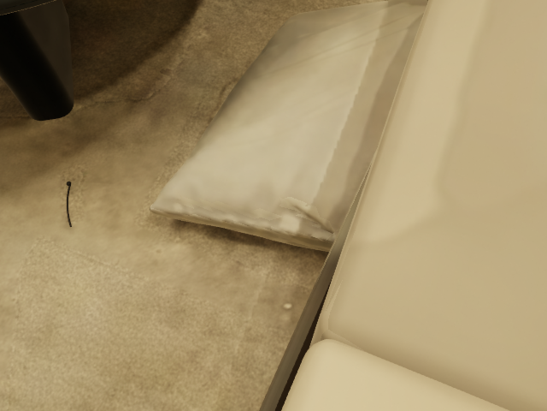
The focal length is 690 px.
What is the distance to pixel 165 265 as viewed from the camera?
1.031 meters

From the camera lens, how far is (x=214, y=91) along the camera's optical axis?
117.8 centimetres

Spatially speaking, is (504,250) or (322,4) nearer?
(504,250)

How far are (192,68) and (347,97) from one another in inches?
13.19

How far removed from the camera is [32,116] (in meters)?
1.127

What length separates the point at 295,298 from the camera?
1.011 meters

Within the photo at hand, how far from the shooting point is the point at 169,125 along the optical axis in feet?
3.756

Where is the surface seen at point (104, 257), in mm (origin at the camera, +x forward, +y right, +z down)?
(1035, -253, 78)

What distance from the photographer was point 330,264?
33.64 inches

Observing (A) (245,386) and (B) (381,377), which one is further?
(A) (245,386)

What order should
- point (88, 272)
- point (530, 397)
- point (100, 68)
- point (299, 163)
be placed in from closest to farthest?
point (530, 397), point (299, 163), point (88, 272), point (100, 68)

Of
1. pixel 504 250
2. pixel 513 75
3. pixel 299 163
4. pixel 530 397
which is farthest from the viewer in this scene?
pixel 299 163

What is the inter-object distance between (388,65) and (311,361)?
572 millimetres

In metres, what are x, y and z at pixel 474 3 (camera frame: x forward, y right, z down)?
(0.761, 0.223, -0.223)

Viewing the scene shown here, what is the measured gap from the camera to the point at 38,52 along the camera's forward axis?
97.7cm

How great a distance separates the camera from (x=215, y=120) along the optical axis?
3.425 feet

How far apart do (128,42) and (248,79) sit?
27.6 centimetres

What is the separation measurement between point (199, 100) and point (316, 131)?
11.22 inches

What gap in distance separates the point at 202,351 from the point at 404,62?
0.518 meters

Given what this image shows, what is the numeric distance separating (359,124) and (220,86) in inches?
12.36

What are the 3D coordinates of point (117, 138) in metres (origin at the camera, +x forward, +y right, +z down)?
(1.132, -0.256, -0.110)

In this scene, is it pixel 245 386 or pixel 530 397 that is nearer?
pixel 530 397

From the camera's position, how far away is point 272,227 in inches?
37.63
